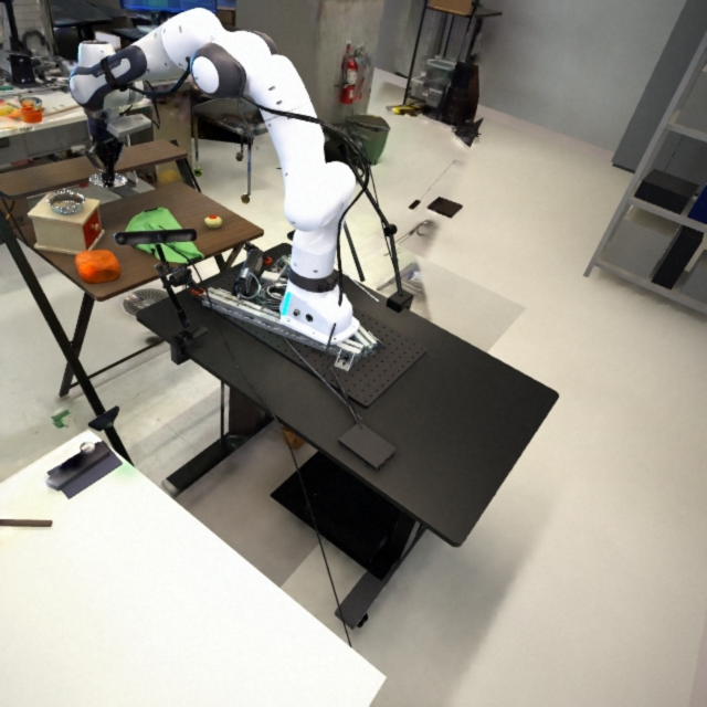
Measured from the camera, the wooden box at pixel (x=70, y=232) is 1.57 m away.
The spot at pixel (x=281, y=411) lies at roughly 1.28 m from the camera.
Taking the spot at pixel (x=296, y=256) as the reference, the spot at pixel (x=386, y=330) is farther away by 0.21 m.
